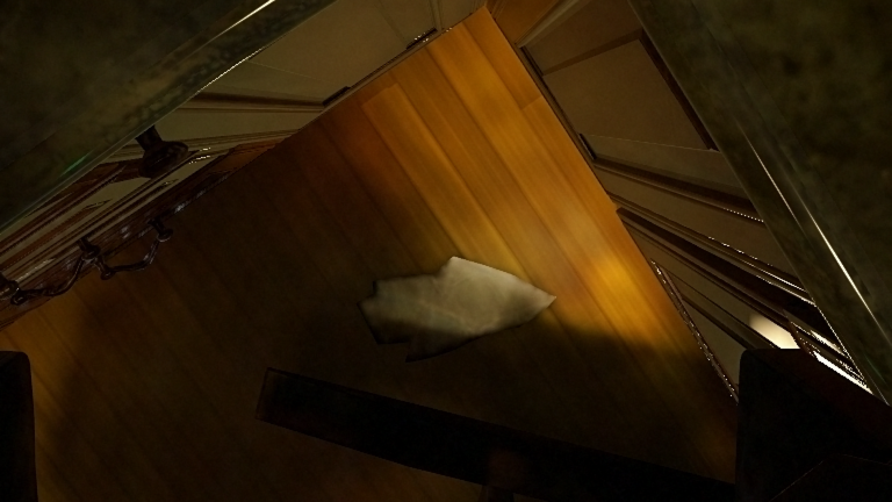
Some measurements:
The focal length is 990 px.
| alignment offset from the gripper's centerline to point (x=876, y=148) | 17.6 cm to the right, 2.2 cm up |
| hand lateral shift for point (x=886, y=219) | 18.2 cm to the right |
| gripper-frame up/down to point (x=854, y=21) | 7.1 cm up |
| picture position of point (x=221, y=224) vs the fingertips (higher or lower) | higher |
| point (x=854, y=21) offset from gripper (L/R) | 16.4 cm to the right |
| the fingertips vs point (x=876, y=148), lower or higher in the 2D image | lower |
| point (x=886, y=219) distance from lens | 39.2 cm |
